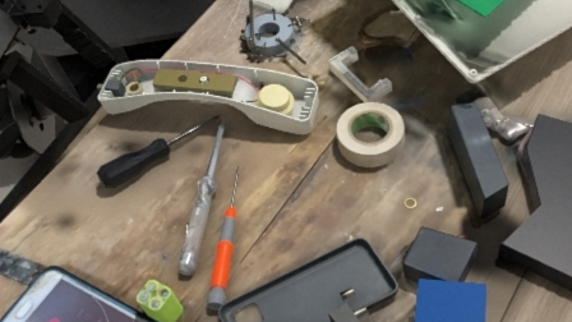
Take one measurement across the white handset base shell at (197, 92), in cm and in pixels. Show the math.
True size ≈ 20.9 cm
Endpoints: (104, 82), (317, 105)
Apparent size = sqrt((317 - 104)^2 + (105 - 82)^2) = 214 px
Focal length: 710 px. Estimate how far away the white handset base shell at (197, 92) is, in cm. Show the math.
Distance = focal length * true size / apparent size = 710 * 20.9 / 214 = 69.3 cm
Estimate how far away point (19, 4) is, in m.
0.611
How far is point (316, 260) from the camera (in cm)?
57.8
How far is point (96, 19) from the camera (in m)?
1.073
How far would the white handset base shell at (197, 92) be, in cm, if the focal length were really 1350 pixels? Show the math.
Distance = focal length * true size / apparent size = 1350 * 20.9 / 214 = 131.8 cm
